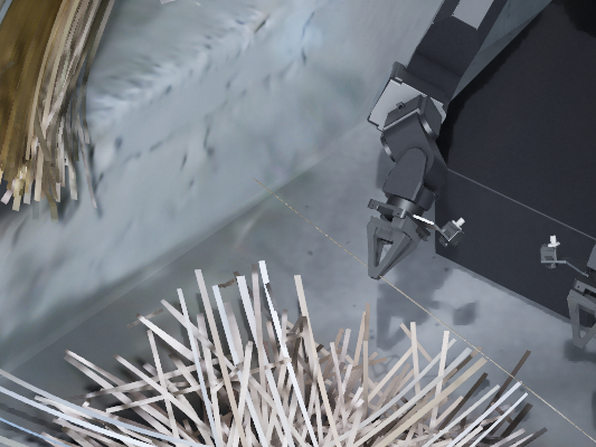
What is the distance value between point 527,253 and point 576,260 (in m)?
0.521

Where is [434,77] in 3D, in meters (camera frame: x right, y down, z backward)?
(0.214, -0.229, -4.472)

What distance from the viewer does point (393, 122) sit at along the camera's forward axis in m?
4.277

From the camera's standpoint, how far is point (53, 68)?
455.5 cm

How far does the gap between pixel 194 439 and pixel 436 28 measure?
2.440 ft

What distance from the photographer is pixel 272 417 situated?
4.393 meters

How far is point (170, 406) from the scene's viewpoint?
14.589 ft

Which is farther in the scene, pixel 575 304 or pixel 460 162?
pixel 460 162

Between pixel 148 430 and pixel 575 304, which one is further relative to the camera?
pixel 148 430

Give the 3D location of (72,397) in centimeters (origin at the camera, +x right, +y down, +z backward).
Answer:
(-35.6, 27.4, -448.5)

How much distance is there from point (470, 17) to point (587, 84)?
370 millimetres

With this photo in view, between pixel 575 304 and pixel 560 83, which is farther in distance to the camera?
pixel 560 83

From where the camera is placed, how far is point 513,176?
14.880 ft

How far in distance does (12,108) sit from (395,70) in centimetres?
60.1

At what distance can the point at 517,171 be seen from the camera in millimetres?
4542

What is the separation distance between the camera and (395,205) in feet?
13.733

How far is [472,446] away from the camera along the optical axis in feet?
14.259
